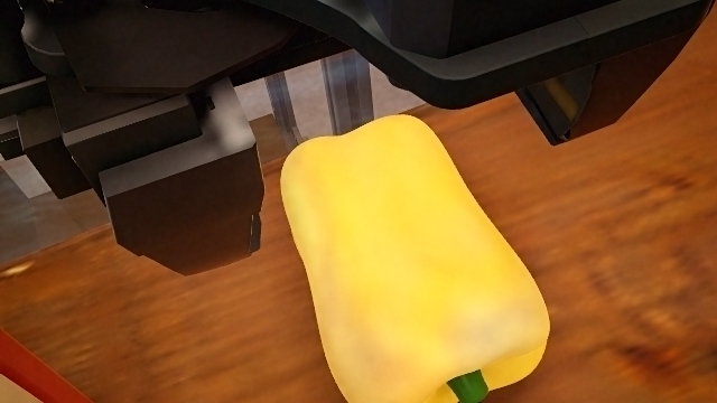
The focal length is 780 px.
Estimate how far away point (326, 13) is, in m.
0.061
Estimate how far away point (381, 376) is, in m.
0.134
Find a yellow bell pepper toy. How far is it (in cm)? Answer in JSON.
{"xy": [427, 294], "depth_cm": 13.9}
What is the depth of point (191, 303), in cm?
18.4
